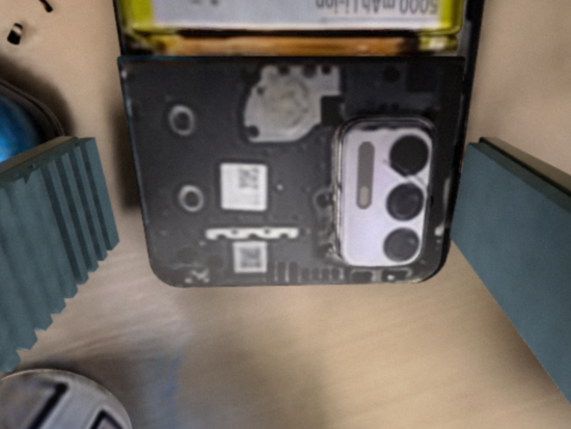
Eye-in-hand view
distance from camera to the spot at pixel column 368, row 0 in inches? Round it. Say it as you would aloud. Three inches.
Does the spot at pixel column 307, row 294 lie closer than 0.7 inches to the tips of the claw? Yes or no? No.
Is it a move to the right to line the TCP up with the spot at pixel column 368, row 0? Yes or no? Yes.
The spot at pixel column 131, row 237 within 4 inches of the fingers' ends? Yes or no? Yes.
